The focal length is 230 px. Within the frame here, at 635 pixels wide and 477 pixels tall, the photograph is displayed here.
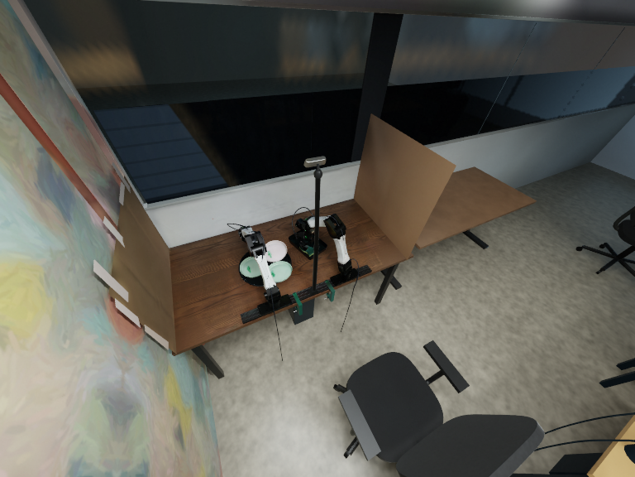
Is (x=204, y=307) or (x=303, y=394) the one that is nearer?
(x=204, y=307)

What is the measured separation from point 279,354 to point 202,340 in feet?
2.74

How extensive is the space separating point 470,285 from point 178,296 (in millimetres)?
2734

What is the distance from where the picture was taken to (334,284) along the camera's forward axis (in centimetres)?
153.9

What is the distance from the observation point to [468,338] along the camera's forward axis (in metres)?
2.12

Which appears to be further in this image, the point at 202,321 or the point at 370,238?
the point at 370,238

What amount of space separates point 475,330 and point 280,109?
2477 mm

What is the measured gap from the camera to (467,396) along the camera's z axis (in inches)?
70.83

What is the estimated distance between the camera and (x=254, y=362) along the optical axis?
1.89m

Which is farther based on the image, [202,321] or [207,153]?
[207,153]

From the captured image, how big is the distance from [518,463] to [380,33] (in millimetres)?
2073

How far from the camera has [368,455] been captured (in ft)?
3.35

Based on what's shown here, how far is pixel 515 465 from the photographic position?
2.336ft

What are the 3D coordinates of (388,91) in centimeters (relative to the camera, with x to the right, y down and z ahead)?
(51.8, -107.5, 171.4)

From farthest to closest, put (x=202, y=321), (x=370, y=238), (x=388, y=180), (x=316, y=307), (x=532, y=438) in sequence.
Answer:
(x=316, y=307), (x=370, y=238), (x=388, y=180), (x=202, y=321), (x=532, y=438)

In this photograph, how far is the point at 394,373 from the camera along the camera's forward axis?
4.760 ft

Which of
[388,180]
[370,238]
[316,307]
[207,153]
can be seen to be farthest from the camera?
[316,307]

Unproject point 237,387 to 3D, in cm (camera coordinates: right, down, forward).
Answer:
(-60.3, 112.1, 176.7)

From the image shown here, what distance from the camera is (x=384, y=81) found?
5.389 ft

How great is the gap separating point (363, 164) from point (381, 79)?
1.952 feet

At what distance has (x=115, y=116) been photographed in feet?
3.75

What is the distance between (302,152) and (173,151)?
82.5 centimetres

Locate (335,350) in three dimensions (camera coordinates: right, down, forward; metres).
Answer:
(0.151, 0.951, 1.985)
